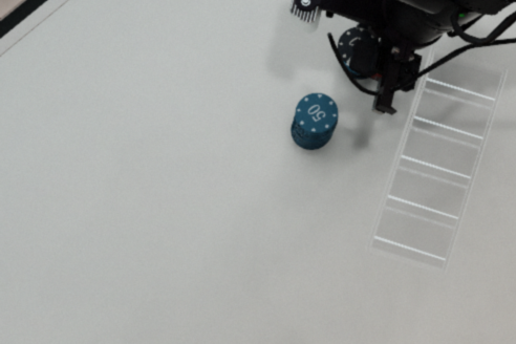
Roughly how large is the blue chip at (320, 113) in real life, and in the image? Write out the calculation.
True size ~ 3.8 cm
Edges: (294, 113), (337, 113)
Apparent size = 337 - 294 = 43 px
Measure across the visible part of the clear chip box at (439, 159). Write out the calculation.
True size ~ 7.5 cm
Edges: (397, 147), (477, 171)
Apparent size = sqrt((477 - 397)**2 + (171 - 147)**2) = 84 px
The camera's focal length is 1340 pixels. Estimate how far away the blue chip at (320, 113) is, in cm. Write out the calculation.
Depth = focal length * true size / apparent size = 1340 * 3.8 / 43 = 118.4 cm
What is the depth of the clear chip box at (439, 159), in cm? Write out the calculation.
Depth = focal length * true size / apparent size = 1340 * 7.5 / 84 = 119.6 cm
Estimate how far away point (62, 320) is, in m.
1.18
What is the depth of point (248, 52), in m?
1.28
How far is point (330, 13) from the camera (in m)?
1.11
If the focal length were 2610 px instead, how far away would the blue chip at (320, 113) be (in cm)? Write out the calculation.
Depth = focal length * true size / apparent size = 2610 * 3.8 / 43 = 230.7 cm
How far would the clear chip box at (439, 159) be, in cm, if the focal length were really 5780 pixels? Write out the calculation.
Depth = focal length * true size / apparent size = 5780 * 7.5 / 84 = 516.1 cm
